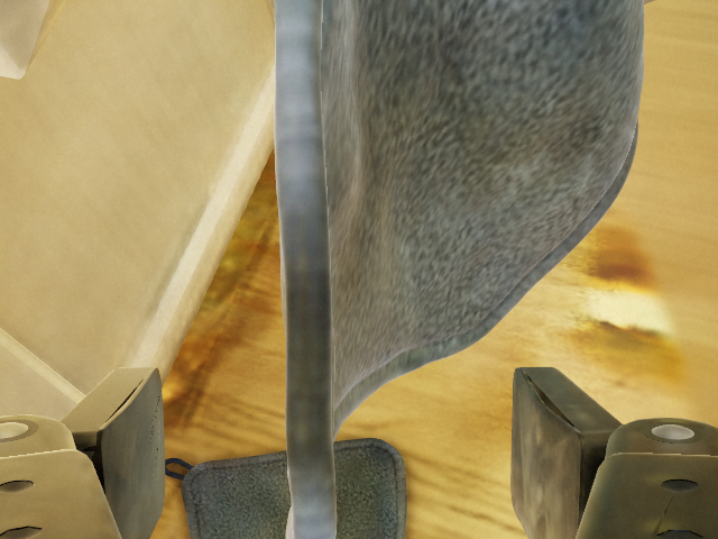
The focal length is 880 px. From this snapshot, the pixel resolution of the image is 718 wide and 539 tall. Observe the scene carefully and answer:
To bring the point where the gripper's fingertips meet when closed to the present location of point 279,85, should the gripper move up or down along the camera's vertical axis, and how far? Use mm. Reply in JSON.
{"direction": "up", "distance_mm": 46}

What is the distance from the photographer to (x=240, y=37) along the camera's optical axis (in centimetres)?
72.8

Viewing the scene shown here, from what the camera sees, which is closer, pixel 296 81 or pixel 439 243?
pixel 296 81

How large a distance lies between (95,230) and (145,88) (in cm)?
10.6

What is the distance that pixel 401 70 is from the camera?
16.4 centimetres

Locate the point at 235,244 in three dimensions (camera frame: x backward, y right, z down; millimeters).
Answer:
(-941, -133, -27)

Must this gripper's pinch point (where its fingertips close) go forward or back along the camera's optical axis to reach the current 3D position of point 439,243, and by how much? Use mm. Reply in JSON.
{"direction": "forward", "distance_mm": 100}

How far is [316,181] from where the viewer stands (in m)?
0.105

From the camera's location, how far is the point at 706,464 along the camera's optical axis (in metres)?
0.063

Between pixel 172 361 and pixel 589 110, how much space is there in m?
0.563

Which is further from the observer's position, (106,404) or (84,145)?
(84,145)

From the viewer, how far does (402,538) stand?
0.768m

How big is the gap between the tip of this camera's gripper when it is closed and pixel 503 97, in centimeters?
9.2

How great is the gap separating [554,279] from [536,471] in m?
0.772

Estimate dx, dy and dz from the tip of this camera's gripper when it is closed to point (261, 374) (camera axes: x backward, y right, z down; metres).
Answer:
(-0.730, -0.092, 0.079)

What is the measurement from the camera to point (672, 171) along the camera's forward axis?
0.903 metres

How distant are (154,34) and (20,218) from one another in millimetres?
170

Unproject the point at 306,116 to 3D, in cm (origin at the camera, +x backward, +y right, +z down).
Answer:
(-10.3, -0.6, -1.8)

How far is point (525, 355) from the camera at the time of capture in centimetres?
83.6

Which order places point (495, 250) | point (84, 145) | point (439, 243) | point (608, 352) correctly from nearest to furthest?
point (439, 243) → point (495, 250) → point (84, 145) → point (608, 352)

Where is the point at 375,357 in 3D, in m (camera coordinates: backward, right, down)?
(-0.230, 0.004, 0.023)

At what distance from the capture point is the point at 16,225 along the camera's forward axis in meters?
0.517

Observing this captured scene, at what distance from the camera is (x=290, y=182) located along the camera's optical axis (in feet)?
0.343

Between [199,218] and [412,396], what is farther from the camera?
[412,396]

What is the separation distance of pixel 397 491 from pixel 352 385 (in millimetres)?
594

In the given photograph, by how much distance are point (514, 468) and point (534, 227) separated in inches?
5.55

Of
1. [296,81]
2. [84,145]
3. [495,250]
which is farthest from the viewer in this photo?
[84,145]
